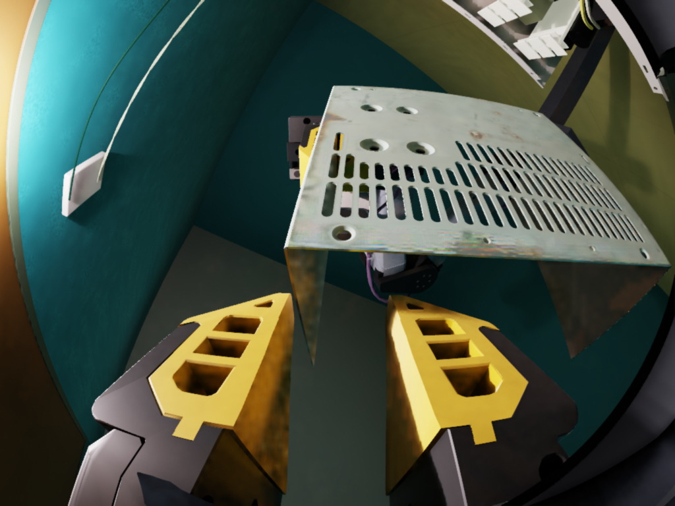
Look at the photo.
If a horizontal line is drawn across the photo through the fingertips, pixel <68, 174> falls above it.
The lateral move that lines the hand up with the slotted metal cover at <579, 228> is 13.8 centimetres to the right.
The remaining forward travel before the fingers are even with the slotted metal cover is 4.6 centimetres.
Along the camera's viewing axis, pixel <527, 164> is 18.4 centimetres out.
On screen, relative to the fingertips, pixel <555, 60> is higher.
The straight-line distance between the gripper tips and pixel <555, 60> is 28.9 centimetres.
